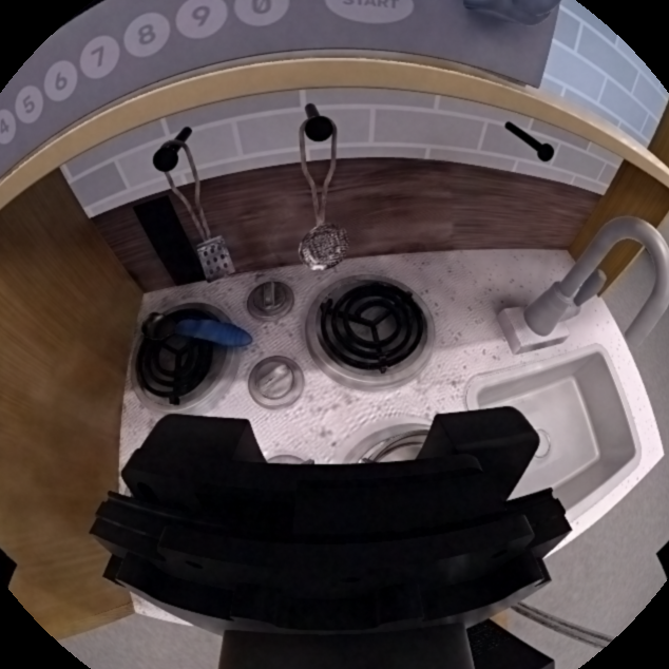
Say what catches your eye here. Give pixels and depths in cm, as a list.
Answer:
- tap spout (655, 306): 11.3 cm
- stove knob (272, 379): 24.1 cm
- silver hanging skimmer ladle (302, 249): 23.6 cm
- blue utensil (217, 330): 25.6 cm
- grey hanging slotted turner (226, 271): 25.6 cm

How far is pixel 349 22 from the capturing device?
0.142 ft

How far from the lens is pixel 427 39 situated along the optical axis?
48 millimetres

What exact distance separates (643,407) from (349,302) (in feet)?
1.478

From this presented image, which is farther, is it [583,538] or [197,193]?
[583,538]

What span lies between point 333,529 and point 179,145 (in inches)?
8.64

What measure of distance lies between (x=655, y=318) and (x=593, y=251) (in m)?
0.083

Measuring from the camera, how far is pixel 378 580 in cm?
2.6

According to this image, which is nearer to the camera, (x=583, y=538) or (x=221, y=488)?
(x=221, y=488)

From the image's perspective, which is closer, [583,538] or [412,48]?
[412,48]

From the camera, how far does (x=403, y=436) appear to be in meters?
0.188

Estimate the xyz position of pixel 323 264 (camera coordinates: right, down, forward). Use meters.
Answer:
(-0.010, -0.065, 0.257)

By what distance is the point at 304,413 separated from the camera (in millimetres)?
246

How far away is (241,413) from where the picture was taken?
245mm

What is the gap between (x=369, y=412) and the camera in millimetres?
246

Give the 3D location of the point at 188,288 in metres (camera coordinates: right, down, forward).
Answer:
(-0.183, -0.058, 0.321)

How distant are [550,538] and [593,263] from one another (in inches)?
10.49

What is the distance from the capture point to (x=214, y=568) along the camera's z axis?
25 millimetres
